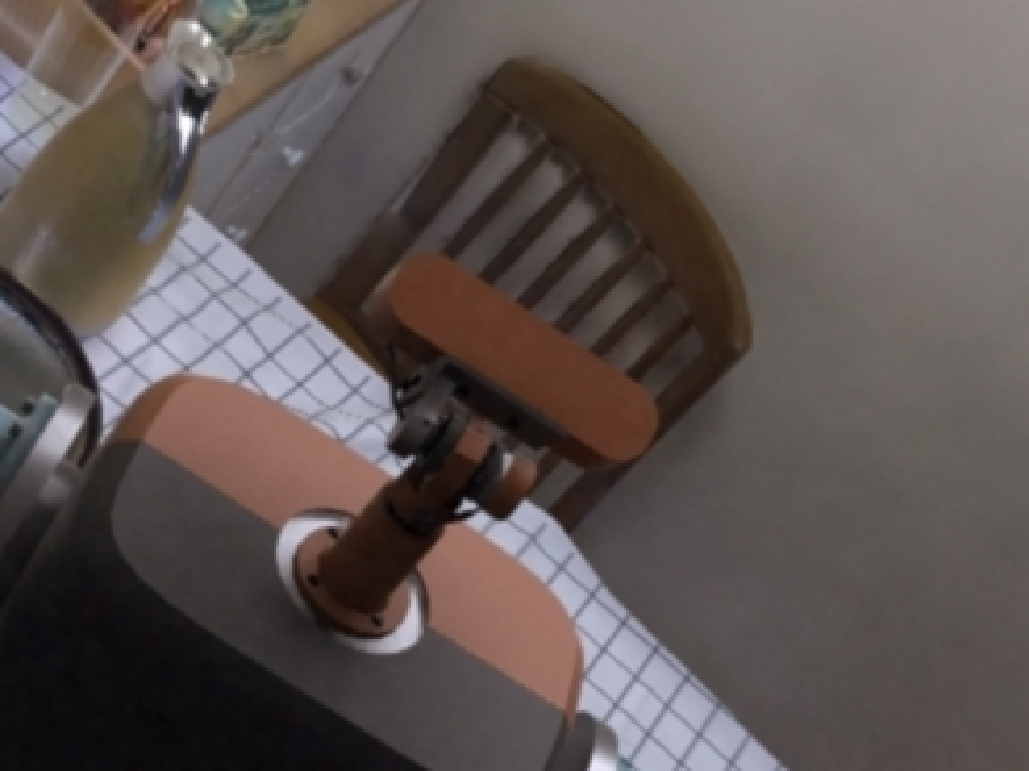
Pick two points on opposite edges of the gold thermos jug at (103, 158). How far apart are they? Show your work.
Real size ≈ 12.4 cm
Edge pixels: (59, 128), (184, 212)
Size in the image = sqrt((184 - 59)^2 + (212 - 128)^2) = 151 px
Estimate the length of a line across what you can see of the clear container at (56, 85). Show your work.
Real size ≈ 14.2 cm
Edge pixels: (23, 135), (110, 5)
Size in the image = sqrt((110 - 23)^2 + (135 - 5)^2) = 156 px
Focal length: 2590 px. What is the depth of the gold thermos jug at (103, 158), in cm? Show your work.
Depth = focal length * real size / size in the image = 2590 * 12.4 / 151 = 212.7 cm
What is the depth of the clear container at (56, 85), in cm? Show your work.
Depth = focal length * real size / size in the image = 2590 * 14.2 / 156 = 235.8 cm
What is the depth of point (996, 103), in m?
2.70
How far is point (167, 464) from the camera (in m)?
1.34
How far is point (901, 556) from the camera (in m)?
2.95
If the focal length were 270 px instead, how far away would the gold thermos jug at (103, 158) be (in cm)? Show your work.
Depth = focal length * real size / size in the image = 270 * 12.4 / 151 = 22.2 cm
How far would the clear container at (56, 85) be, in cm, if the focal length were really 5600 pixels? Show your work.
Depth = focal length * real size / size in the image = 5600 * 14.2 / 156 = 509.7 cm
